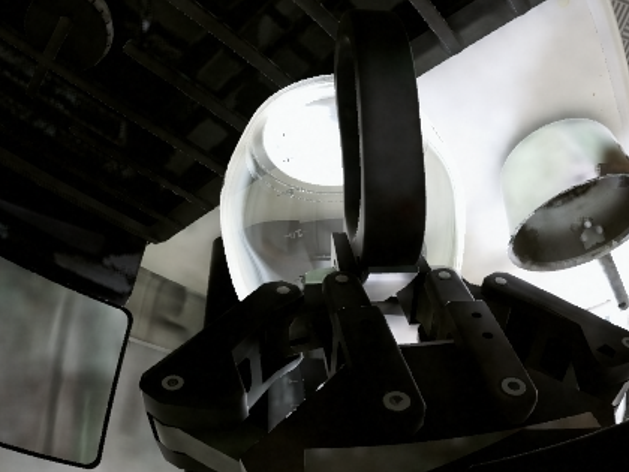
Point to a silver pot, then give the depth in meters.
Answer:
(575, 198), 0.390 meters

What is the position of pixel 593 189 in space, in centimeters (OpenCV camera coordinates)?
(30.3, -4.4, 37.2)

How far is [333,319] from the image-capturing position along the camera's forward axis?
0.110m

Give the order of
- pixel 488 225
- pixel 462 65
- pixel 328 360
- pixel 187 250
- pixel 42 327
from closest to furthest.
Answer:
pixel 328 360, pixel 462 65, pixel 42 327, pixel 488 225, pixel 187 250

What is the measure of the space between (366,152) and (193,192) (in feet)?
0.879

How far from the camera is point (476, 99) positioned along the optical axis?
0.989 ft

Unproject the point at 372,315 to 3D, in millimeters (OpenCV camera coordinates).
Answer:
(14, 20, 101)

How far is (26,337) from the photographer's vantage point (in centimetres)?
29.8

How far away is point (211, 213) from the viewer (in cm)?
43.5

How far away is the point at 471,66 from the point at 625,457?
29.9 cm

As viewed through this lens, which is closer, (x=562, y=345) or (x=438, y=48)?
(x=562, y=345)

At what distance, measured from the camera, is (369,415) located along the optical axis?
0.072 metres

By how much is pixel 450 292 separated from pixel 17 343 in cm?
35.9

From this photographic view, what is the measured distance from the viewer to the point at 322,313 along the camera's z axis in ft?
0.399

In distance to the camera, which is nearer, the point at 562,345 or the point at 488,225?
the point at 562,345

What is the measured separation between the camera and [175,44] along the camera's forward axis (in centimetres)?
28.7

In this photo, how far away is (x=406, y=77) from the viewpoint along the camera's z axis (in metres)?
0.127

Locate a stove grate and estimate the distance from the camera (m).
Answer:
(186, 210), 0.381 m

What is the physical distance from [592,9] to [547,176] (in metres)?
0.137
